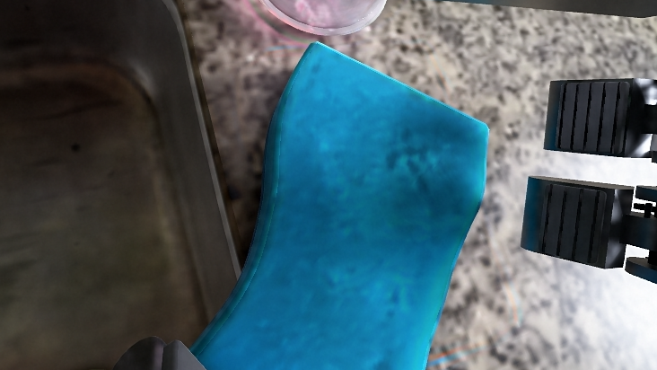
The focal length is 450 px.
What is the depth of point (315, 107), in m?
0.15
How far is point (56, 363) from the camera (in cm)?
25.7
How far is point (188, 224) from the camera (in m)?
0.28
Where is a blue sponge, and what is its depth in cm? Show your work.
Position in the image: (337, 283)
Opposite edges: (257, 214), (449, 283)
Size in the image = √((449 − 257)² + (283 − 214)²) = 204 px
Actual size ≈ 6.3 cm
Depth = focal length × actual size ÷ size in the image = 450 × 6.3 ÷ 204 = 13.9 cm
